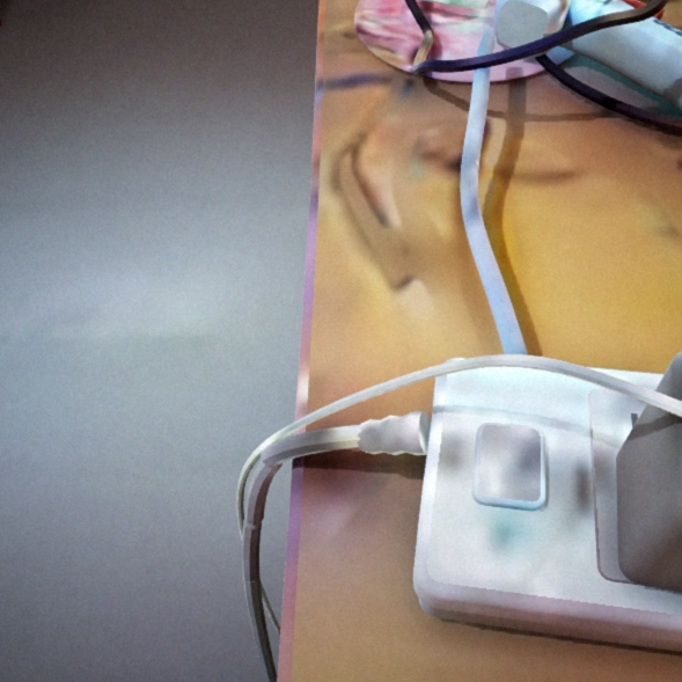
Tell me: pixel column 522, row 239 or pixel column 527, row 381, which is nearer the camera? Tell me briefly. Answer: Pixel column 527, row 381 is closest.
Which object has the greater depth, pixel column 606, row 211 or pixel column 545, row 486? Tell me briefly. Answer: Pixel column 606, row 211 is further.
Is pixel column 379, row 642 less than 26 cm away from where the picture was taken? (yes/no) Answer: Yes
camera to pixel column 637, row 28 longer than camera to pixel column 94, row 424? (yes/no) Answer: No
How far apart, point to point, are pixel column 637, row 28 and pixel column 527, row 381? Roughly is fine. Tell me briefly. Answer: That's roughly 18 cm.
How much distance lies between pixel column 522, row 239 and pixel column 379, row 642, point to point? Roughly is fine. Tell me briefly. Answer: It's about 15 cm.
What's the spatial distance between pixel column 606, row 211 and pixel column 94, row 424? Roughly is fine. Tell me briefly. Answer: I get 95 cm.
